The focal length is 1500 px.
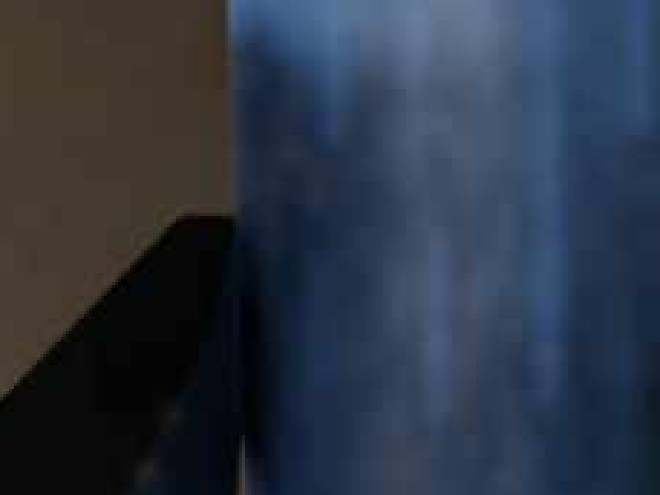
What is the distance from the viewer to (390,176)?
85 mm

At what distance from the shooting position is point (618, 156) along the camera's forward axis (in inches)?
3.33

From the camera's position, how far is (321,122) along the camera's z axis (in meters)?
0.09

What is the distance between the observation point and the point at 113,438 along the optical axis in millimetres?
79

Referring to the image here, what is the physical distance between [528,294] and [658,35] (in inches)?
0.65

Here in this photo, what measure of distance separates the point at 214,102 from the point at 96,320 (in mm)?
81

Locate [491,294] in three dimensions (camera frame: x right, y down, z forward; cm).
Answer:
(0.9, 0.3, 8.6)

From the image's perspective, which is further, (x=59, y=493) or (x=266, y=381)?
(x=266, y=381)

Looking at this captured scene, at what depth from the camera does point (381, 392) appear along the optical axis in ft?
0.29

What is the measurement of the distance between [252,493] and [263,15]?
0.03 m

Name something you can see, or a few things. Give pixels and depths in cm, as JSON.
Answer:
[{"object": "thick blue cylinder", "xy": [482, 436], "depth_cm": 8.8}]

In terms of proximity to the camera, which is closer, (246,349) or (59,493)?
(59,493)

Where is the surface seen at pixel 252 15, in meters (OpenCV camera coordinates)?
(-0.005, -0.014, 0.090)

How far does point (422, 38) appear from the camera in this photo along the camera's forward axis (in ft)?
0.27

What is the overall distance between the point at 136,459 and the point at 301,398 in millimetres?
18

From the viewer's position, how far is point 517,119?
8.3cm

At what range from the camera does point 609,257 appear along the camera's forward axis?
8.6 cm
